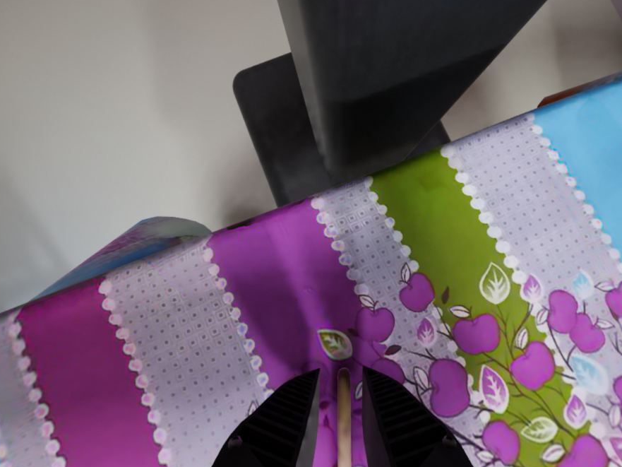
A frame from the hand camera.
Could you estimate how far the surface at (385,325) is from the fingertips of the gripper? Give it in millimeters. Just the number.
38

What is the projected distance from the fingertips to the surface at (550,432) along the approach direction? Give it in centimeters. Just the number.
0.9

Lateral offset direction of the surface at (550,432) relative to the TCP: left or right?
right

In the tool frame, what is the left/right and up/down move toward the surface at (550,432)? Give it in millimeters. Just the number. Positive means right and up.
103, -21

